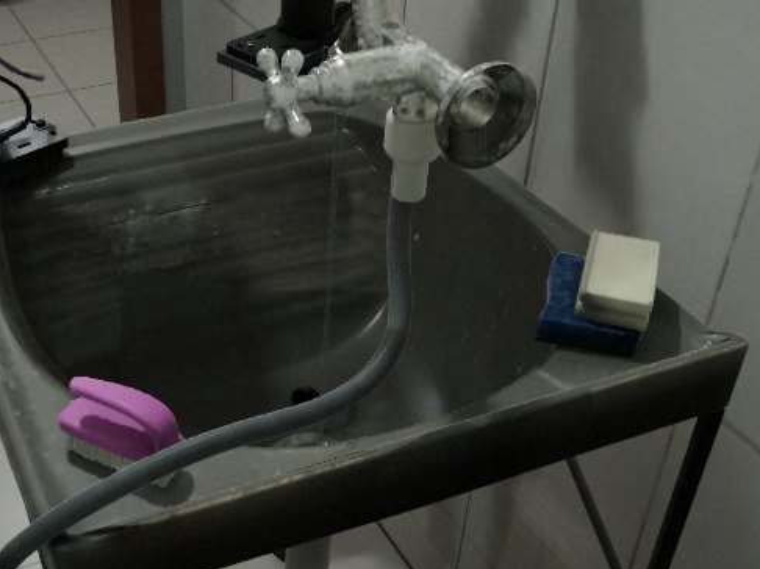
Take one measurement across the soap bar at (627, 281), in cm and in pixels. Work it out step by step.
True size ≈ 5.0 cm
Edges: (583, 273), (654, 287)
Apparent size = √((654 - 583)² + (287 - 273)²) = 72 px
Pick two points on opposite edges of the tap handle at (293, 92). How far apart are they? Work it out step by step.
True size ≈ 2.4 cm
Edges: (264, 96), (309, 90)
Apparent size = √((309 - 264)² + (96 - 90)²) = 45 px
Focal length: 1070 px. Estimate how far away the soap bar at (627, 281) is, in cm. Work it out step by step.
Depth = focal length × true size / apparent size = 1070 × 5.0 / 72 = 74.3 cm
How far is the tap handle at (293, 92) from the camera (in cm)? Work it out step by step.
Depth = focal length × true size / apparent size = 1070 × 2.4 / 45 = 57.1 cm
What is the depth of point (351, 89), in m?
0.574
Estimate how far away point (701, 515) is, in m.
1.156
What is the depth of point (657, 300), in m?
0.828
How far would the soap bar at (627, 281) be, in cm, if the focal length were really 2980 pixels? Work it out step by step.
Depth = focal length × true size / apparent size = 2980 × 5.0 / 72 = 206.9 cm
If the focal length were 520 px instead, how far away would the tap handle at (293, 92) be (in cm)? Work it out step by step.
Depth = focal length × true size / apparent size = 520 × 2.4 / 45 = 27.7 cm
